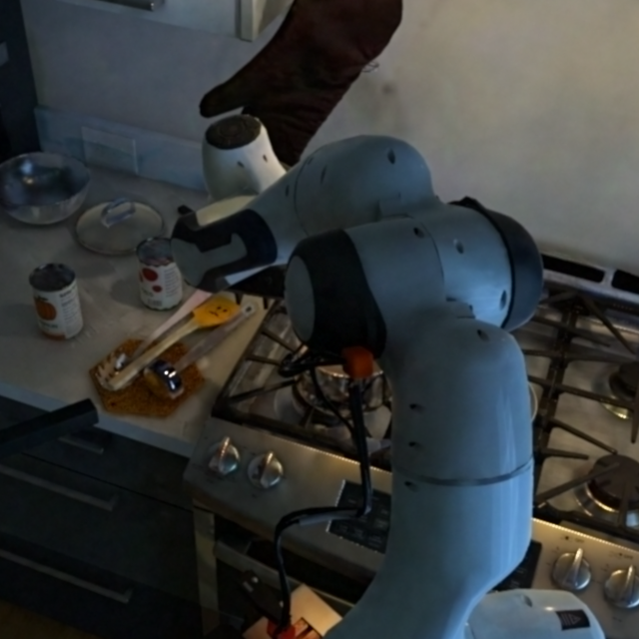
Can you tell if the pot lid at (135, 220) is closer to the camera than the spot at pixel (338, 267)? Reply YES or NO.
NO
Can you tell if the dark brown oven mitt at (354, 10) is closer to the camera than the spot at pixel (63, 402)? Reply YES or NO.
YES
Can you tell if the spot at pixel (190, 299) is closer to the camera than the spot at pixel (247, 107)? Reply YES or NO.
NO
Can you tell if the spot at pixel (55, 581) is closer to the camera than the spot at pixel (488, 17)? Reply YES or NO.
NO
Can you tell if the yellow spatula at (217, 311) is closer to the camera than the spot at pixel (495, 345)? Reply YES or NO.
NO
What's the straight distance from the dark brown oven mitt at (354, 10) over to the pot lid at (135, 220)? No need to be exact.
It comes to 0.7m.
